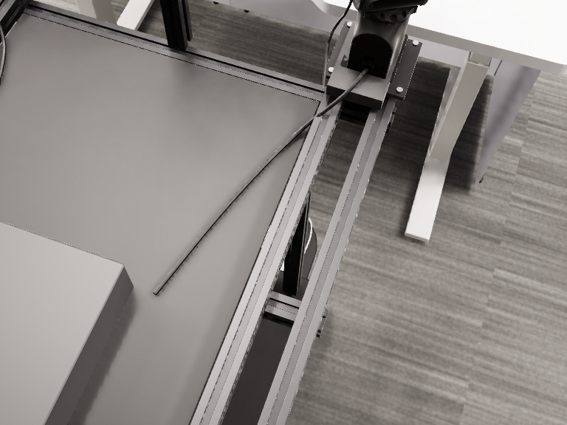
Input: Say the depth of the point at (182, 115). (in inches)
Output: 39.4 inches
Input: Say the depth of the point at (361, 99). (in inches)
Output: 38.2 inches
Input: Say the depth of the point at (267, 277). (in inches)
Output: 33.8 inches
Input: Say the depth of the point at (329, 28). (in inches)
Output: 79.4 inches
